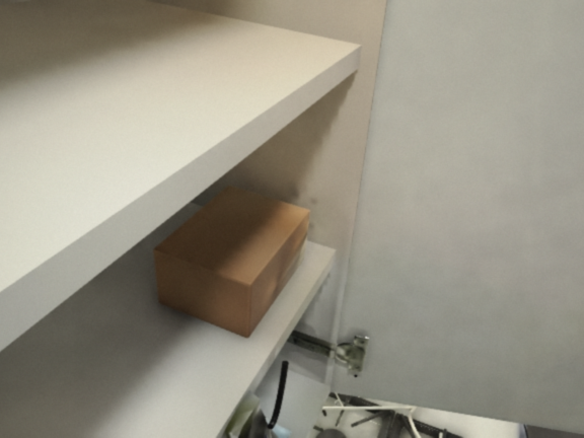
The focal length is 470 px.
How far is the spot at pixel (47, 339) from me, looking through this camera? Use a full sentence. The spot at pixel (47, 339) has a depth from the camera of 14.9 inches.
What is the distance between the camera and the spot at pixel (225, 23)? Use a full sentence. The image puts the spot at pixel (225, 23) at a depth of 15.4 inches.
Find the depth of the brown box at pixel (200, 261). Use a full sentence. The z-distance from the camera to the brown box at pixel (200, 261) is 14.7 inches.
